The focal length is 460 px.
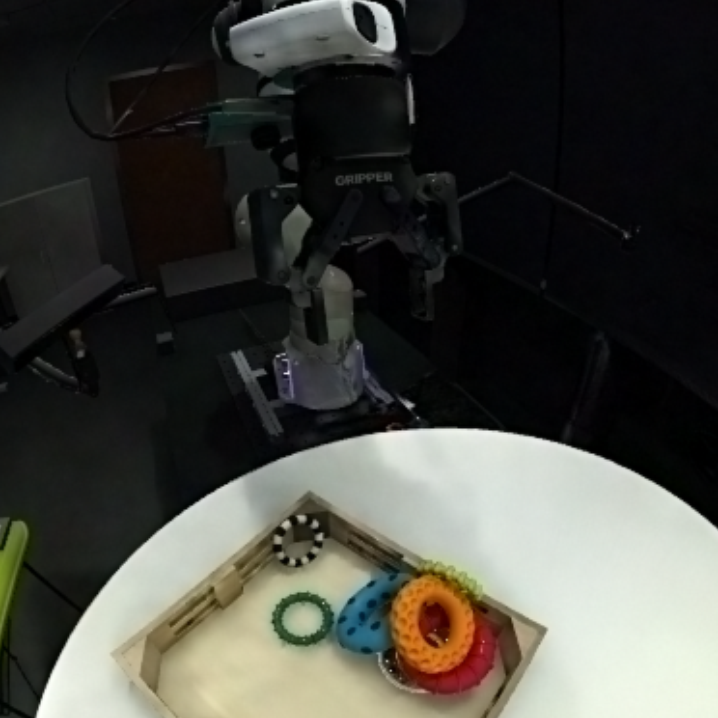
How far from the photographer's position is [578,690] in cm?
34.3

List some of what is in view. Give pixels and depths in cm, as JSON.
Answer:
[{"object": "blue ring", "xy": [352, 618], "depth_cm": 39.0}, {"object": "wooden crate", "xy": [217, 686], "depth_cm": 34.5}, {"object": "orange ring", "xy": [456, 601], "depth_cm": 36.3}]

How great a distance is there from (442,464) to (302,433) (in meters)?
0.301

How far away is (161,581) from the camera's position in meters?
0.444

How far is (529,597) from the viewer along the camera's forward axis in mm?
443

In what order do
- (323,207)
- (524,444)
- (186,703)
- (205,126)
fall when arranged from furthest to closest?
(524,444), (186,703), (205,126), (323,207)

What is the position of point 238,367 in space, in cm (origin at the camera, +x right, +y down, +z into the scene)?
(-26.2, 1.7, 98.3)

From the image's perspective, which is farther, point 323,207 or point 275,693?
point 275,693

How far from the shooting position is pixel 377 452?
0.645 m

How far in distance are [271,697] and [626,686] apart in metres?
0.365

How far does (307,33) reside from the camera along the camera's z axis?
18.3 cm

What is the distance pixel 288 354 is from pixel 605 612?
0.648m

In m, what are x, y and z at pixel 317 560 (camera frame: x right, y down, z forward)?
(-0.044, 0.225, 0.483)

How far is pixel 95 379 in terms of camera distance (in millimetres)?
470

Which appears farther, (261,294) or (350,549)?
(261,294)

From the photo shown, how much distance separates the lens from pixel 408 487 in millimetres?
588

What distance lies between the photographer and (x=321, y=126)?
0.805 feet

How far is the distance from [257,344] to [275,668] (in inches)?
34.47
